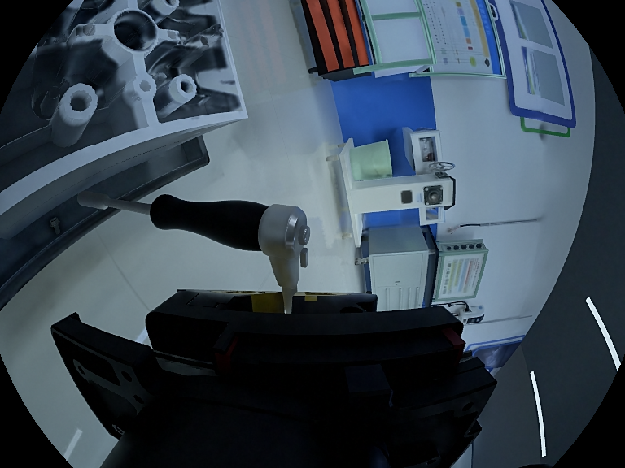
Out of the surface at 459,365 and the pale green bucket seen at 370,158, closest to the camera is the surface at 459,365.
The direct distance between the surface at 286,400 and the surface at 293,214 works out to 6.6cm.
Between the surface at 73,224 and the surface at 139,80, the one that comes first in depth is the surface at 139,80.
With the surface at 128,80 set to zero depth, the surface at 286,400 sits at -5.7cm.
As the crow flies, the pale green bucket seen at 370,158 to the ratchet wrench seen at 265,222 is 169.9cm.
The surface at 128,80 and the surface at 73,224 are 19.1cm apart.
